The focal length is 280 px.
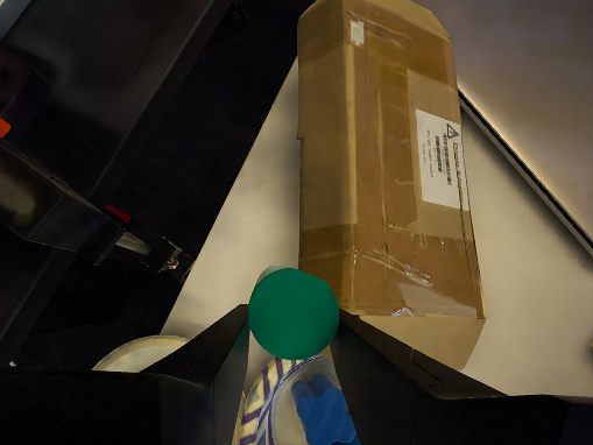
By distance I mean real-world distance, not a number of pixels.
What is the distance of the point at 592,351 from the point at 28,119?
1.448 feet

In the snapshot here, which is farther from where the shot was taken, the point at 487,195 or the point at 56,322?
the point at 487,195

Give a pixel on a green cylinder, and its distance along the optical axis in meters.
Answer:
(286, 296), 0.090 meters

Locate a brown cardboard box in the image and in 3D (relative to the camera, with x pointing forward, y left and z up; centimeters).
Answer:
(421, 274), at (20.1, -7.8, -3.5)

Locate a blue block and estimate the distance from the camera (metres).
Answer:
[331,428], 0.195 metres

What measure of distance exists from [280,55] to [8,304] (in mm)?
1356

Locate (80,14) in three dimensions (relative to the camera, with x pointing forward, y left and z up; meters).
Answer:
(0.131, 0.113, 0.108)

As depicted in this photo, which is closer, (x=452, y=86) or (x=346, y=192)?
(x=346, y=192)

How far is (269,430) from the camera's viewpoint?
21.5 centimetres

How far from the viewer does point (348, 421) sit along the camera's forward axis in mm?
198

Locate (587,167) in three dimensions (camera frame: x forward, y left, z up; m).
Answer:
(0.307, -0.256, 0.049)

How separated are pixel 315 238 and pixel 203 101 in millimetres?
1137

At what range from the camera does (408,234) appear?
0.203m

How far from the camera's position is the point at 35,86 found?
0.111 m

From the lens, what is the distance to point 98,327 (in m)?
0.852

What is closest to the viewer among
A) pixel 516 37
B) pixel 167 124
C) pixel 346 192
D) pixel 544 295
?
pixel 346 192

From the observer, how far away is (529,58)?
0.331 m

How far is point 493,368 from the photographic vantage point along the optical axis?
0.267 m

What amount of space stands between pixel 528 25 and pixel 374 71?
229 millimetres

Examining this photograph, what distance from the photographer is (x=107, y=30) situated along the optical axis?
0.428ft
